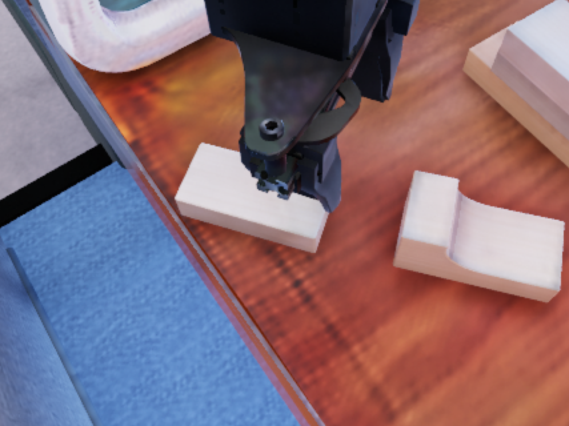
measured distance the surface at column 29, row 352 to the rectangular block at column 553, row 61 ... 0.387 meters
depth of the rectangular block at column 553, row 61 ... 0.238 meters
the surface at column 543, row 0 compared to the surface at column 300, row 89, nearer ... The surface at column 300, row 89
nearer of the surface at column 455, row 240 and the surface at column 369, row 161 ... The surface at column 455, row 240
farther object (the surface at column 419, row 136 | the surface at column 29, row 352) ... The surface at column 29, row 352
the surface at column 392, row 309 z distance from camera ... 0.240 meters
